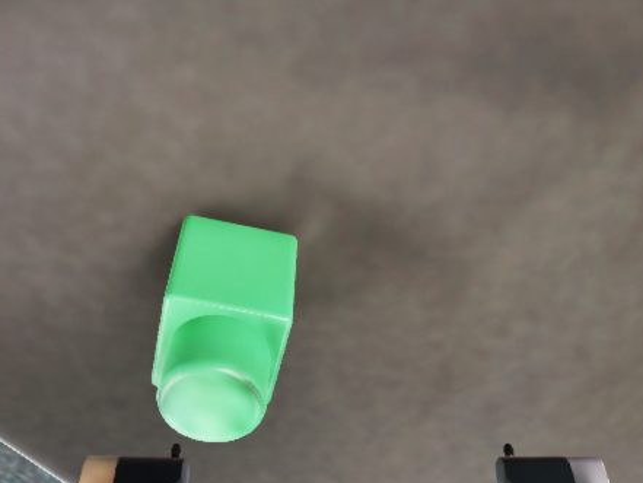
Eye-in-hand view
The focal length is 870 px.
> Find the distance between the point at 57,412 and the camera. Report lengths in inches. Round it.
~11 inches
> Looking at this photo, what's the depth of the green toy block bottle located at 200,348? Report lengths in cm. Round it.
~20 centimeters
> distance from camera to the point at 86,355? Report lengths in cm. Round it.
~26 centimeters
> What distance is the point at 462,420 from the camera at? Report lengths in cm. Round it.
~28 centimeters
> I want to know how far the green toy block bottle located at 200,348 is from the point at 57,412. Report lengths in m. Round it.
~0.10 meters
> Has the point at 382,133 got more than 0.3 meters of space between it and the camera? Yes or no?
No
